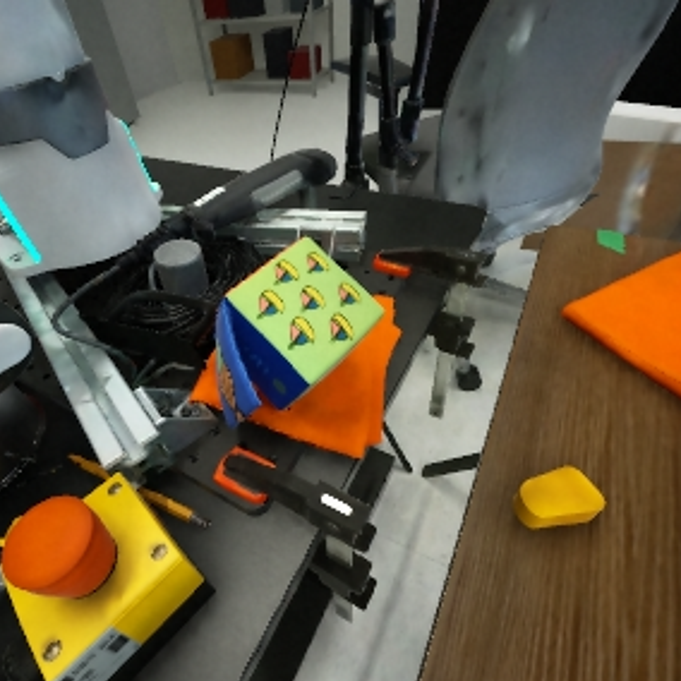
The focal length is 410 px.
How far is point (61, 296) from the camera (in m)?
0.39
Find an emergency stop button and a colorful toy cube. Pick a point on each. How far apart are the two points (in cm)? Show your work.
Emergency stop button: pixel (106, 559), depth: about 19.1 cm
Colorful toy cube: pixel (320, 329), depth: about 24.6 cm
Difference across the image: about 15.3 cm
Depth difference = 24.6 - 19.1 = 5.5 cm
Total distance = sqrt(difference across the image^2 + depth difference^2) = sqrt(15.3^2 + 5.5^2) = 16.3 cm
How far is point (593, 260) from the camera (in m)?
0.42
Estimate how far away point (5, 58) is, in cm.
28.3
